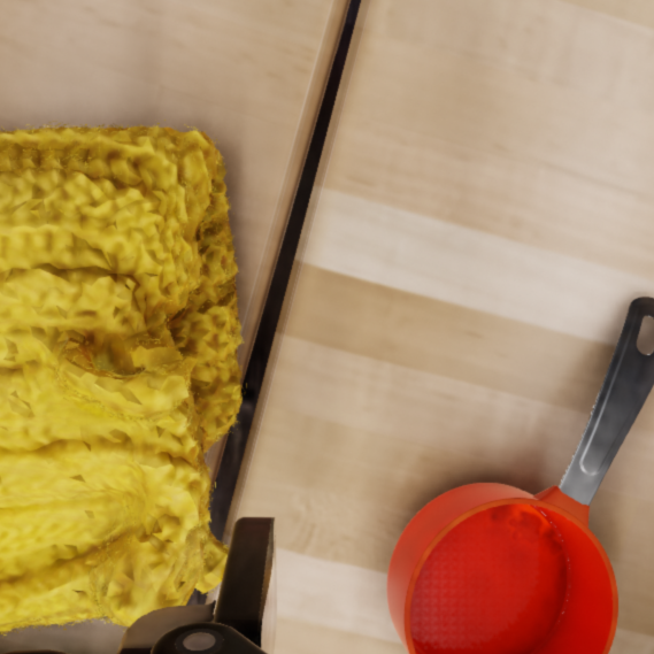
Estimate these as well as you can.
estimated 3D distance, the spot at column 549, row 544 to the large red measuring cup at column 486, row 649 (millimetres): 44
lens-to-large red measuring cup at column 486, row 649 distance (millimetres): 308
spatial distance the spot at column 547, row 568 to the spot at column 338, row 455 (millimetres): 87
